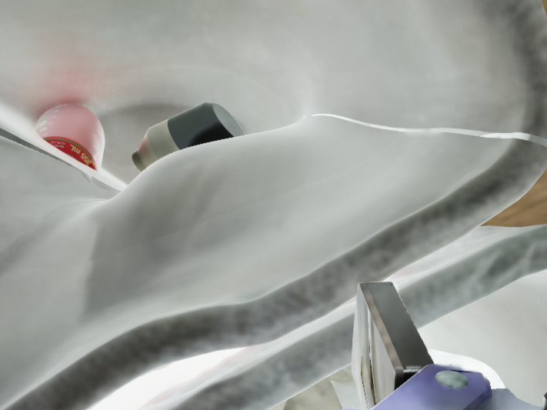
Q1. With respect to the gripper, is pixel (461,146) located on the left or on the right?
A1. right

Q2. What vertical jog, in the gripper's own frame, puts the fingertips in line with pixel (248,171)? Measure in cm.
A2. 7.1 cm down

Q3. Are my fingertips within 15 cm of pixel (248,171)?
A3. no

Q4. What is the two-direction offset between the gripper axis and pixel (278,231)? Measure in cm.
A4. 4.8 cm to the right, 7.3 cm down

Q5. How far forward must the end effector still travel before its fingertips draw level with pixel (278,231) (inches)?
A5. 8.7 in

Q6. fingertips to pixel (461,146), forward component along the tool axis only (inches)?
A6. 7.7 in

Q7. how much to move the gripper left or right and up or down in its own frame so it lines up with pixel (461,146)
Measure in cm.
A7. 12.3 cm to the right, 2.3 cm down

